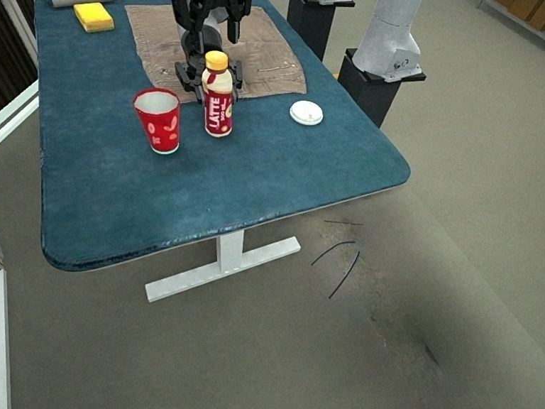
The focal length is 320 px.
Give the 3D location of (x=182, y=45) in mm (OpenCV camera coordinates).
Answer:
(-191, -343, 704)

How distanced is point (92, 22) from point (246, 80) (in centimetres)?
42.5

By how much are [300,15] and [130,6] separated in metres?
0.601

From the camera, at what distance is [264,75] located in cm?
85.9

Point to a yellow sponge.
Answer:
(91, 20)

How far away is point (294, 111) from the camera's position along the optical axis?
76.3 centimetres

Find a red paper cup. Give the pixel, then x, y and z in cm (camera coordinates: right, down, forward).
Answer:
(159, 131), at (-20.2, -13.4, 59.4)

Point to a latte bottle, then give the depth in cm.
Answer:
(213, 96), 61.6 cm

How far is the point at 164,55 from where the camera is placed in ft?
2.814

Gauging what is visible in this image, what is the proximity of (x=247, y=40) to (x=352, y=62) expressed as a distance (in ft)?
1.067

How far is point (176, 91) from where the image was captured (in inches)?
30.08

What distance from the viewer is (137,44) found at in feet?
2.825

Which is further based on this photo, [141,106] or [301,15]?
[301,15]

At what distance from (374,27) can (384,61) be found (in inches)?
3.69

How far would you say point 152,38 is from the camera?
34.94 inches

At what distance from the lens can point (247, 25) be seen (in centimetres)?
102.0

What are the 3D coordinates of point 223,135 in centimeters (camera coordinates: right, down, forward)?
(-10.5, -14.9, 69.8)

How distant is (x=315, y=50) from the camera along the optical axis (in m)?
1.361

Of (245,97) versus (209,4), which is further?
(245,97)

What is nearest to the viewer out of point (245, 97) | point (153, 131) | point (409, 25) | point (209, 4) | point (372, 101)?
point (209, 4)
